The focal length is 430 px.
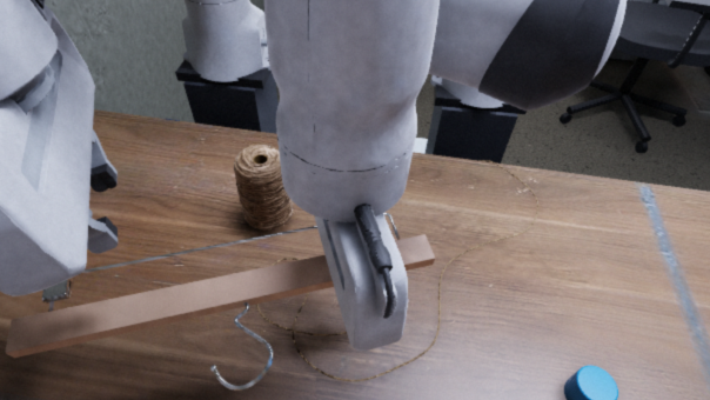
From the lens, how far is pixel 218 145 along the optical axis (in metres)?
0.720

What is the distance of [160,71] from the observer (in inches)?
59.99

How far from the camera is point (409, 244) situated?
0.409 metres

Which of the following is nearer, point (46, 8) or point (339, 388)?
point (46, 8)

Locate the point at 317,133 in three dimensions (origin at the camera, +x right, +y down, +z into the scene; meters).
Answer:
(-0.020, -0.036, 0.232)

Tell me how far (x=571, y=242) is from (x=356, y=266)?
1.511 feet

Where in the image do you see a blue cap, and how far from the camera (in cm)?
[584, 384], 43.9 cm

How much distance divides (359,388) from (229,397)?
0.136 m

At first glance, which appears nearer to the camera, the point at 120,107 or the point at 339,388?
the point at 339,388

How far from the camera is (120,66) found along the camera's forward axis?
1.312 meters

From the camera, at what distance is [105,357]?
47.7 centimetres

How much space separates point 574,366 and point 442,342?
14.8cm

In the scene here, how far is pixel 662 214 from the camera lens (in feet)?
2.118

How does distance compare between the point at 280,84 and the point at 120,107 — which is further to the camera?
the point at 120,107

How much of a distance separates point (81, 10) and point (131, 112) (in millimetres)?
339

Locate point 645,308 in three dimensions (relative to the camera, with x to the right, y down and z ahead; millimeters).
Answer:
(363, 136, 538)

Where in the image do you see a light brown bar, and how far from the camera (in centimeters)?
(134, 308), 35.6 centimeters

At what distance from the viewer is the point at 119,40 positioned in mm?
1290

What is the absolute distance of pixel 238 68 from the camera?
0.821m
